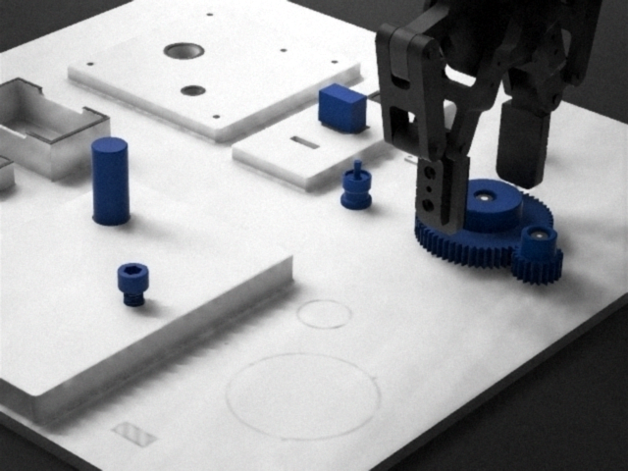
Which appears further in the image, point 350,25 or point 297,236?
point 350,25

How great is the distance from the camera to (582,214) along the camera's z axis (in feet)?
3.02

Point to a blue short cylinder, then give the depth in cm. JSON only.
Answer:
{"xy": [111, 170], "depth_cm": 86.1}

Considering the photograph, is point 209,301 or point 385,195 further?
point 385,195

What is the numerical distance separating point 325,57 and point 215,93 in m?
0.07

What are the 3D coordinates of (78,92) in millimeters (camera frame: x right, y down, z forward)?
(-121, -74, 1023)

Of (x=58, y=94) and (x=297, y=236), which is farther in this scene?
(x=58, y=94)

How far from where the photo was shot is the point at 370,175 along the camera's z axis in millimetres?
919

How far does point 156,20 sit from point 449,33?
325mm

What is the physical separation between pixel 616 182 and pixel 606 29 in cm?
19.8

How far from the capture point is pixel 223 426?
30.19 inches

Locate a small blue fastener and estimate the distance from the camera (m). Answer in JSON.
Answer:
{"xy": [131, 274], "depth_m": 0.817}

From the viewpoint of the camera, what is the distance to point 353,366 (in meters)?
0.81

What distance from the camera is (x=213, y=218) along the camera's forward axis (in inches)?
34.73

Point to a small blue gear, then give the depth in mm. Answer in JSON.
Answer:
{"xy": [535, 267], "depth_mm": 861}

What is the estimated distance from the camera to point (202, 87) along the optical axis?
101.2 cm

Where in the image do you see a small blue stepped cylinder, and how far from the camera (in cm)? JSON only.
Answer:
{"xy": [359, 199], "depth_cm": 91.9}

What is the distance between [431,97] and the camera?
81.1 centimetres

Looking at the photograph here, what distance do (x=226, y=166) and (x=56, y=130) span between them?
9.1 centimetres

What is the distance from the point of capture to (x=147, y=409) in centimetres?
77.5

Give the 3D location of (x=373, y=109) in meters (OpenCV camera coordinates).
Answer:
(0.030, -0.063, 0.995)
